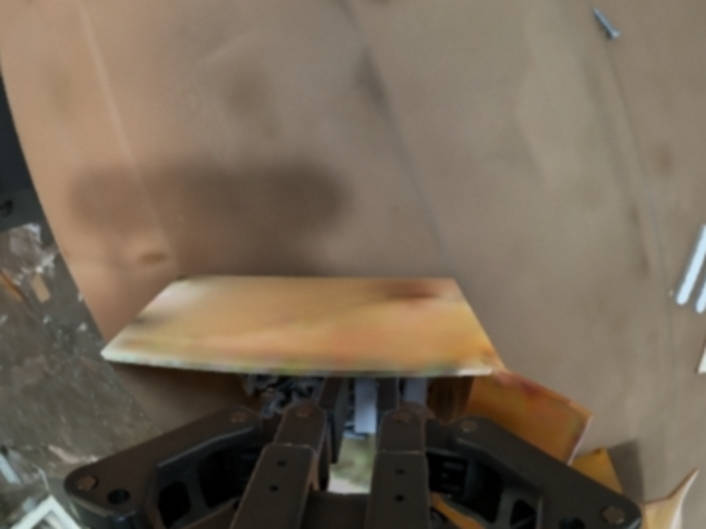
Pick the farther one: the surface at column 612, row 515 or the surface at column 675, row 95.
The farther one is the surface at column 675, row 95.
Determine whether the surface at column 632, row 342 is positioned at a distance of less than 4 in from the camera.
No
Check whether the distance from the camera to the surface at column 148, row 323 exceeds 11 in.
No
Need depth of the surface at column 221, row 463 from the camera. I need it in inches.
About 4.7 in from the camera.
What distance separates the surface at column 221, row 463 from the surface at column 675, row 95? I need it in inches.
Approximately 10.7 in.
